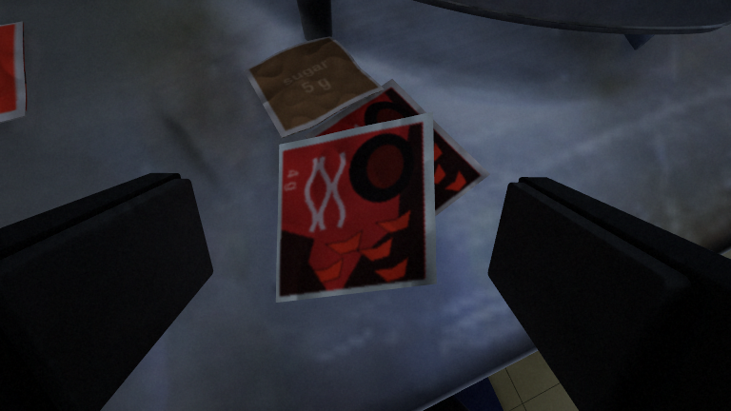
In this picture, how far from the camera is the spot at pixel (665, 22)?
A: 2.0 in B: 3.6 in
B: 3.6 in

Give me the range from the camera to the brown packet at (287, 74).
A: 2.3 in B: 4.6 in C: 9.1 in D: 17.9 in
B: 4.6 in

camera to the spot at pixel (401, 229) distance pls
A: 13.6 in B: 7.1 in C: 3.8 in D: 25.8 in
C: 3.8 in

Range to the red packet at (367, 222)?
A: 2.5 in B: 3.8 in C: 1.7 in D: 1.1 in
B: 3.8 in

Is the distance from the camera to the spot at pixel (38, 240) smaller than the distance from the camera to the spot at pixel (479, 2)?
A: Yes B: No
A: Yes

Let me know the depth of the spot at pixel (647, 27).
A: 3.6 in B: 6.9 in
A: 3.6 in

Estimate how far from the lens the spot at pixel (385, 109) is.
A: 2.2 in B: 4.6 in
B: 4.6 in

